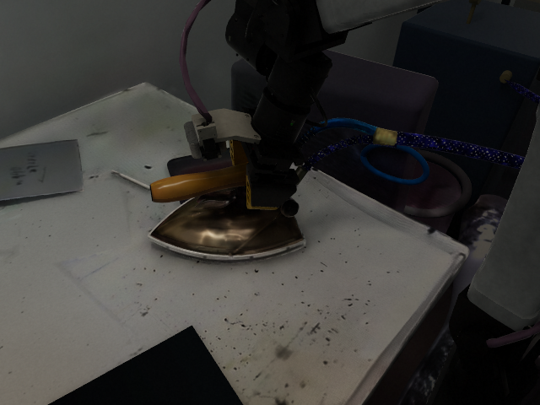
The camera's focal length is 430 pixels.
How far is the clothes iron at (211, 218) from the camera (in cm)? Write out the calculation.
Actual size ≈ 20.4 cm
Edge pixels: (151, 230), (297, 203)
Apparent size = sqrt((297 - 151)^2 + (230 - 203)^2) = 148 px
Depth = focal length * actual size / apparent size = 430 * 20.4 / 148 = 59.3 cm
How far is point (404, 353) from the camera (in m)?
1.33
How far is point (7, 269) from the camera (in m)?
0.56
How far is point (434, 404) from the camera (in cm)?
43.4
